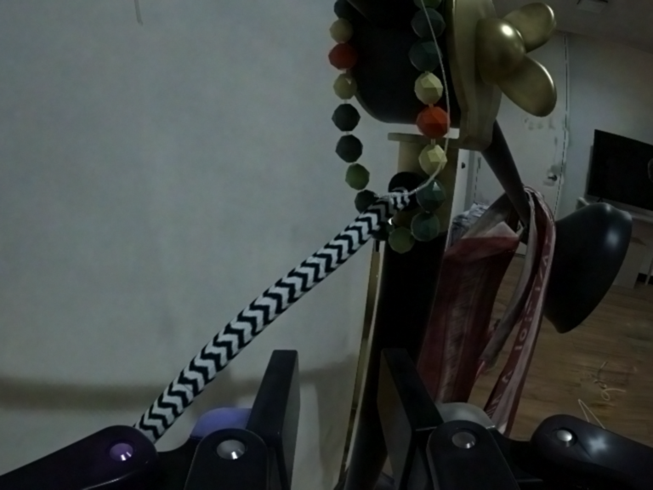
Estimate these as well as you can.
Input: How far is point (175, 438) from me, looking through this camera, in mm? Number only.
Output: 244
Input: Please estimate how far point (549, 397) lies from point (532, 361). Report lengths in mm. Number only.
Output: 297
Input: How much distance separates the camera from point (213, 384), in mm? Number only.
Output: 289
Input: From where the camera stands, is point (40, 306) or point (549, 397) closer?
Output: point (40, 306)
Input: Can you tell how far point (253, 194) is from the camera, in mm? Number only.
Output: 299
